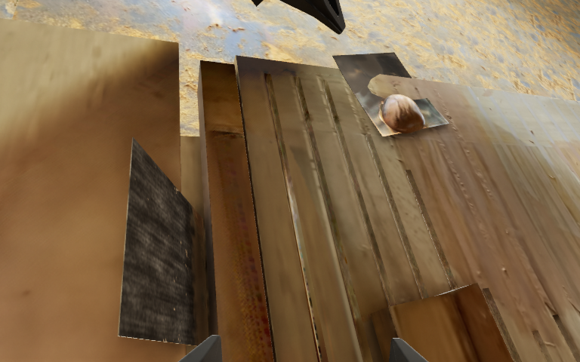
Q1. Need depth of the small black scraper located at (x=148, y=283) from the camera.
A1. That's 15.5 cm.

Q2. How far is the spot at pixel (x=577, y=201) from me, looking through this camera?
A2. I'd say 36.4 cm.

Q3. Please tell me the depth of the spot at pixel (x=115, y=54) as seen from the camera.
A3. I'd estimate 28.1 cm.

